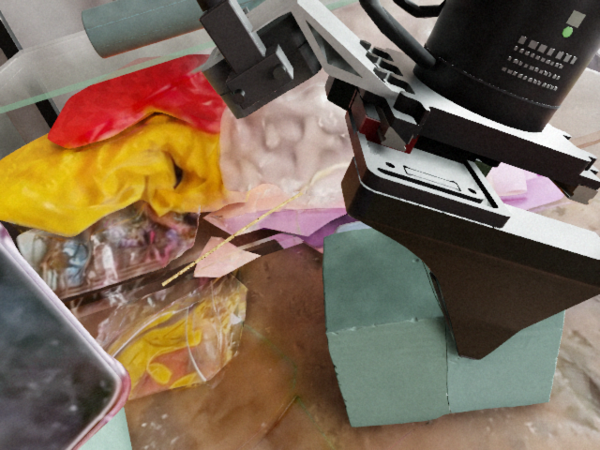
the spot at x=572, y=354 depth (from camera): 26.4 cm
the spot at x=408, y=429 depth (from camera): 25.2 cm
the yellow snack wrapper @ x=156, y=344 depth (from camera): 34.2 cm
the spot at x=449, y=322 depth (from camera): 20.2 cm
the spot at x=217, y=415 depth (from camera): 28.7 cm
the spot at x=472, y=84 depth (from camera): 16.0 cm
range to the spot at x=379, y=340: 21.4 cm
